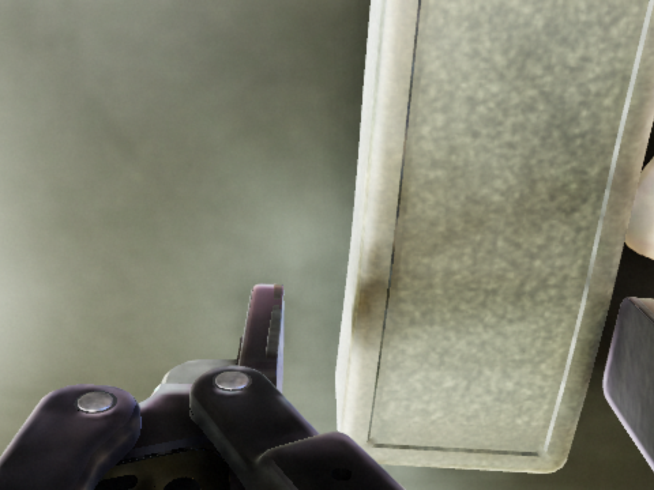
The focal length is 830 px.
When the spot at 333,403 and the spot at 199,66 are compared by camera distance, the farther is the spot at 333,403.
The camera is separated from the spot at 60,434 by 4.1 inches.
The spot at 143,387 has a depth from the camera of 8.3 inches.
The range offset of the spot at 86,229 beyond the spot at 473,53 is 1.9 inches.
The straight-line distance between the spot at 60,434 and the spot at 76,233 is 3.7 inches.
The distance from the camera to the spot at 76,233 is 7.5 inches.
The direct distance between the spot at 143,387 and the spot at 473,53 works out to 4.8 inches.
